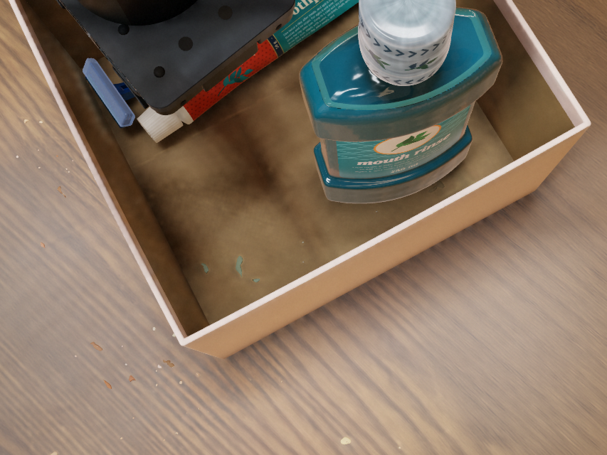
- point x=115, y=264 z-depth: 43.2 centimetres.
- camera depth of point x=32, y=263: 43.5 centimetres.
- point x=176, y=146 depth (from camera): 44.2 centimetres.
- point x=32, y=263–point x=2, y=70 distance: 11.2 centimetres.
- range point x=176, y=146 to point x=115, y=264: 7.0 centimetres.
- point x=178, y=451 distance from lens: 40.8 centimetres.
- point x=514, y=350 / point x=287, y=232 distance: 12.8 centimetres.
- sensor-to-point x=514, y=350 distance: 40.8 centimetres.
